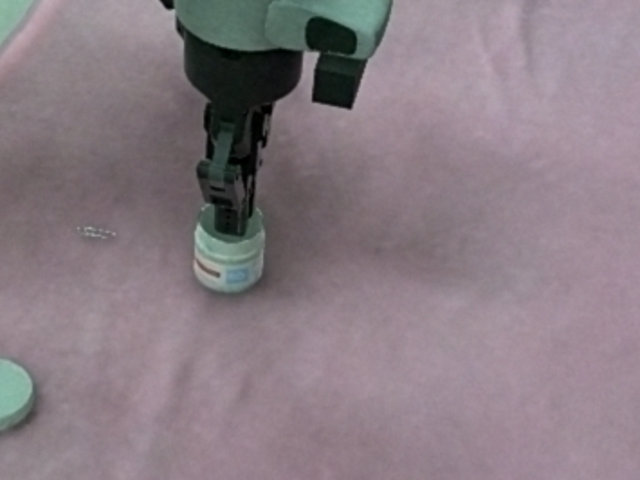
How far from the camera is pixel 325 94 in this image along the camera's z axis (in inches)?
40.52

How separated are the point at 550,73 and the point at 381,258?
0.918 ft

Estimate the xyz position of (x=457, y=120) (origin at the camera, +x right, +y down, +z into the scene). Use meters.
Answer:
(0.109, -0.095, 1.354)

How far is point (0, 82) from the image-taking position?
1.339 m

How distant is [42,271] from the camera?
119.0 centimetres

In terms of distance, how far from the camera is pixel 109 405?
43.45 inches

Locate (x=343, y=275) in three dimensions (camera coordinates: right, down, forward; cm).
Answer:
(1.7, 2.5, 121.2)

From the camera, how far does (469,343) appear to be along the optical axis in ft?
3.842

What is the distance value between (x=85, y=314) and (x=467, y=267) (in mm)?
276

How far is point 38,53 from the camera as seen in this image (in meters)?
1.371

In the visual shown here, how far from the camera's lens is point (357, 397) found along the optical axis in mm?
1125

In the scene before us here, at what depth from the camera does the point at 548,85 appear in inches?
55.02

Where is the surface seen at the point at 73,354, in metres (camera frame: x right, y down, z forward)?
(-0.164, 0.076, 1.134)

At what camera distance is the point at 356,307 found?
1.188m

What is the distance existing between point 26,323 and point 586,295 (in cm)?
39.6

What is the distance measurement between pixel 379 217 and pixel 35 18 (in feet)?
1.133

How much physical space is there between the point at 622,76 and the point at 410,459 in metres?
0.470
